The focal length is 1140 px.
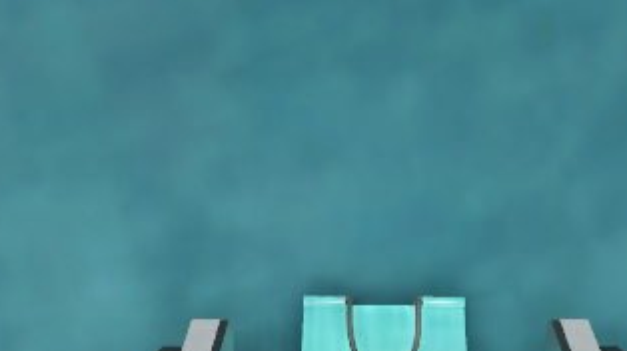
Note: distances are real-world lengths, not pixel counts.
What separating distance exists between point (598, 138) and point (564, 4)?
0.089ft

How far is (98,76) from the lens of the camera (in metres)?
0.23

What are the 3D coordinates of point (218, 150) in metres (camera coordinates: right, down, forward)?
(-0.019, -0.005, 0.225)

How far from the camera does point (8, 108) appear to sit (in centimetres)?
22.7

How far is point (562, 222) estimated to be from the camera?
22.3 cm

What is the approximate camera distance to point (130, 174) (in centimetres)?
22.7

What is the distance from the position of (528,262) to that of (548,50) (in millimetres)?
42

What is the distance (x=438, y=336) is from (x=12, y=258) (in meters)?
0.09

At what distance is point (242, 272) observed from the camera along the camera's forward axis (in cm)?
22.7

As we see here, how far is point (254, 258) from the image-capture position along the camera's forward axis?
227 millimetres

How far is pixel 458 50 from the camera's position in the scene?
221mm

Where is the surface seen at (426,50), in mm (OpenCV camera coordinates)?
(22, -24, 222)

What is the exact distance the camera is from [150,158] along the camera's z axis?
226 mm

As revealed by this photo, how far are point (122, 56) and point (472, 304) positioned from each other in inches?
3.32
